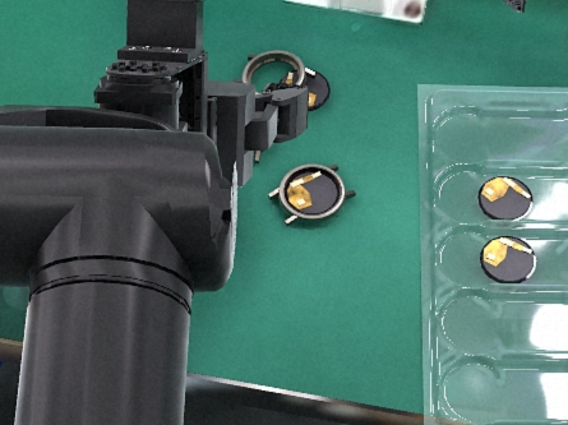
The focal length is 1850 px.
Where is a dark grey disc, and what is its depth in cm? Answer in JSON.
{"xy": [492, 197], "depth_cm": 123.2}
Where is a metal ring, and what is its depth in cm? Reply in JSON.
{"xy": [259, 59], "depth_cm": 129.7}
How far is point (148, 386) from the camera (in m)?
0.81
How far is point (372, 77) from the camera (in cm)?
129.8
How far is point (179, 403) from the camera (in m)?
0.82
